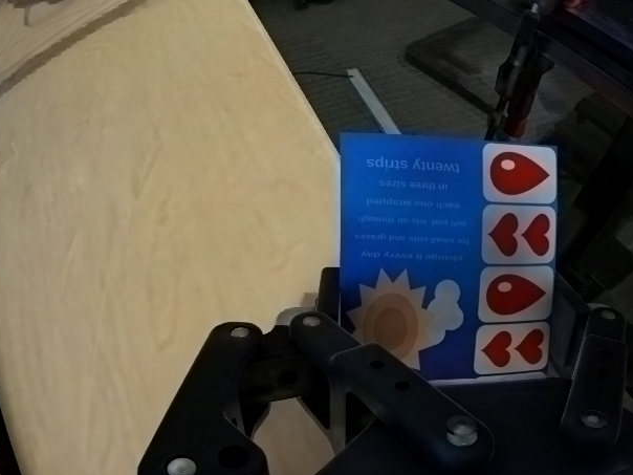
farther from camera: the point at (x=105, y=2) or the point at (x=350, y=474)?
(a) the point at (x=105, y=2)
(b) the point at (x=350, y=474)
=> a
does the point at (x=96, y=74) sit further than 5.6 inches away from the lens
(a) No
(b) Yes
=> b
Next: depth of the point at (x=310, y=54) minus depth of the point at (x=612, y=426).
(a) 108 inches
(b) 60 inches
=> b
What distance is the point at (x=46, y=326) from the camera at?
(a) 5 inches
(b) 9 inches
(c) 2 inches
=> b
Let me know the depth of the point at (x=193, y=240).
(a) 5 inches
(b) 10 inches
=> b
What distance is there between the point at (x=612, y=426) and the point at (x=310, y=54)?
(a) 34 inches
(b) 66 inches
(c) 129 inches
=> b
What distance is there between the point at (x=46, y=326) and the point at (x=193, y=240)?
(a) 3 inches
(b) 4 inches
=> b
